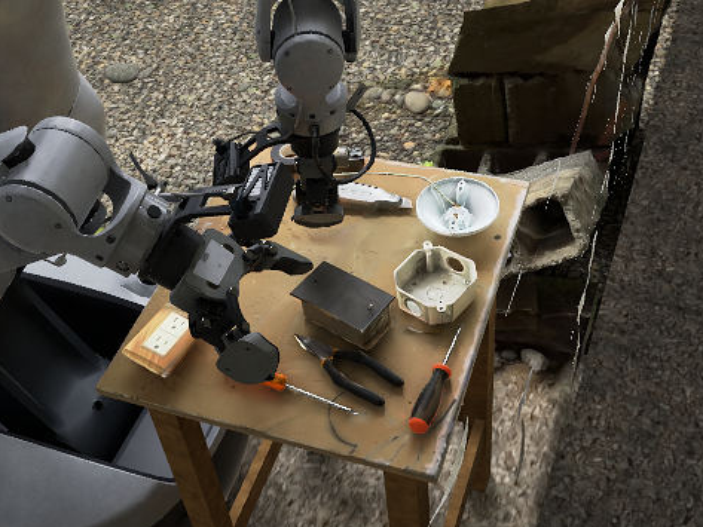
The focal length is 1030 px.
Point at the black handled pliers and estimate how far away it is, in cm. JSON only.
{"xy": [323, 357], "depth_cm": 120.8}
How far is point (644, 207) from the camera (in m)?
2.342
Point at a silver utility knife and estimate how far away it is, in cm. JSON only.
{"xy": [350, 192], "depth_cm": 139.0}
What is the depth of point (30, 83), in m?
1.162
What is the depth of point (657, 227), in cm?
229.3
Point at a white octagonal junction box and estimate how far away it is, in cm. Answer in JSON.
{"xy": [421, 284], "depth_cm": 127.9}
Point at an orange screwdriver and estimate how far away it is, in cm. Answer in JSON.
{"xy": [278, 380], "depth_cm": 117.6}
